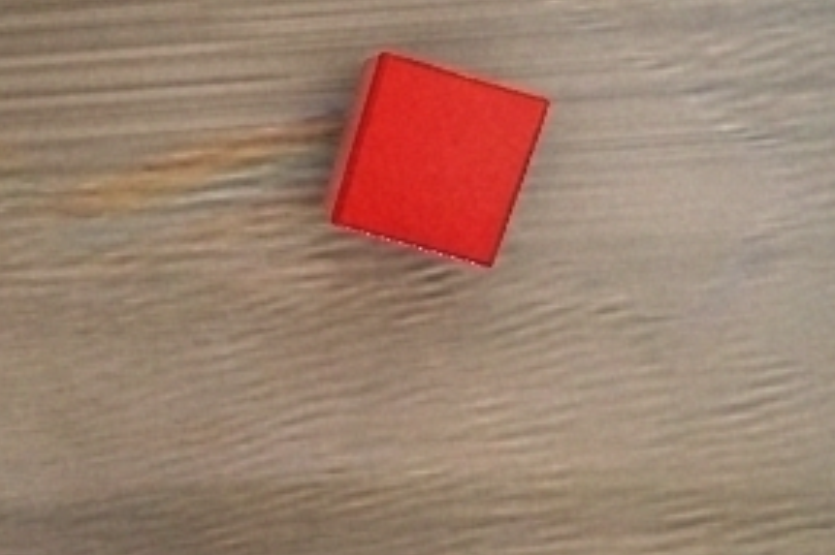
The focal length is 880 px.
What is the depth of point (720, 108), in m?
0.173
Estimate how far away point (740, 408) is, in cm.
19.1
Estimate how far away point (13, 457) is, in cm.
19.3
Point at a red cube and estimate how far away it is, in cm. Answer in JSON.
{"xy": [464, 187], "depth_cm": 14.7}
